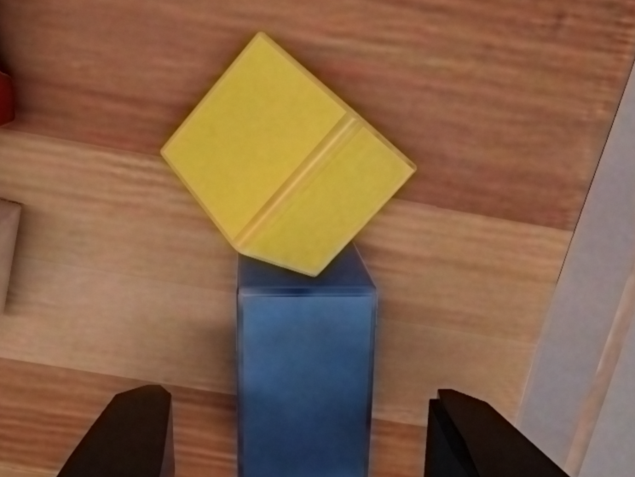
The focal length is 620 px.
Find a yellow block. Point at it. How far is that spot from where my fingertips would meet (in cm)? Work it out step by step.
Where the fingertips would meet: pixel (299, 434), depth ≈ 13.0 cm
Yellow block: pixel (286, 124), depth ≈ 10.2 cm
Forward = object depth − fingertip depth = 10.2 − 13.0 = -2.8 cm
Right of the fingertips ≈ -0.4 cm
Down from the fingertips ≈ -6.3 cm
Total distance = √(forward² + right² + down²) = √((-2.8)² + (-0.4)² + (-6.3)²) = 6.9 cm
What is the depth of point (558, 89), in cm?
14.6
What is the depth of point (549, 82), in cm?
14.5
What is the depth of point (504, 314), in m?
0.158
